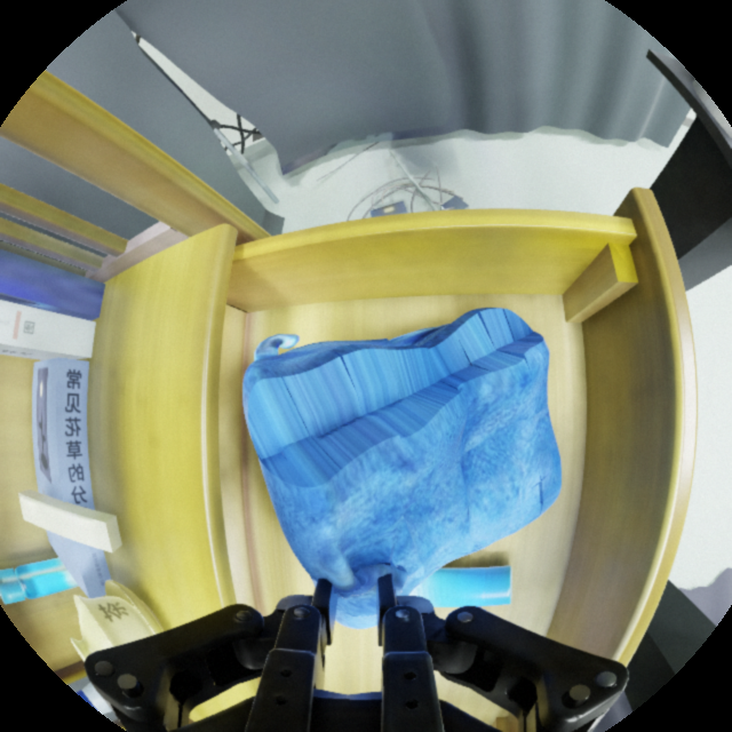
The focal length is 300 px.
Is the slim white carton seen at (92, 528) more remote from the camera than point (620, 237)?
yes

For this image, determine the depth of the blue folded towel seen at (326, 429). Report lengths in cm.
12.7 centimeters, roughly.

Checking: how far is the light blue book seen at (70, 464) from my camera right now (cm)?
I'd say 17.6 centimeters.

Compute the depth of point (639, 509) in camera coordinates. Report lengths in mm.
It's about 103 millimeters away.

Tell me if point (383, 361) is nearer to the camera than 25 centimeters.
yes

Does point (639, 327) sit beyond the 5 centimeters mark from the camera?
yes

